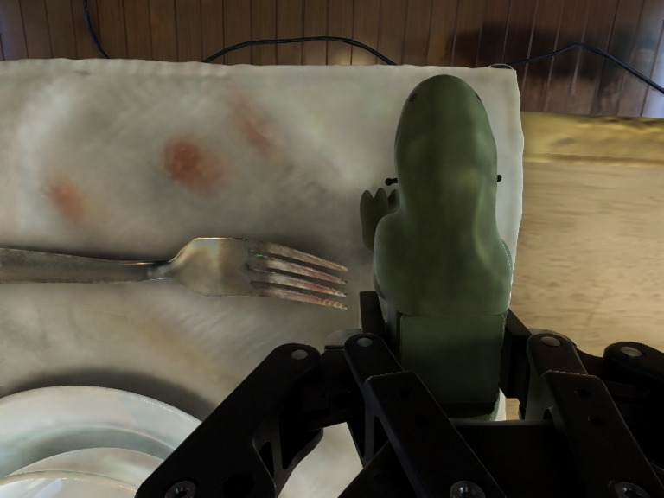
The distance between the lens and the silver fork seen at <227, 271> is 19 cm.
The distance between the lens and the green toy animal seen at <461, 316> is 13 cm.
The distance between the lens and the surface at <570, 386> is 9 cm.
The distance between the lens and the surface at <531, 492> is 8 cm.
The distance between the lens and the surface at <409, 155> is 13 cm.
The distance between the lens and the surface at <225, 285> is 19 cm.
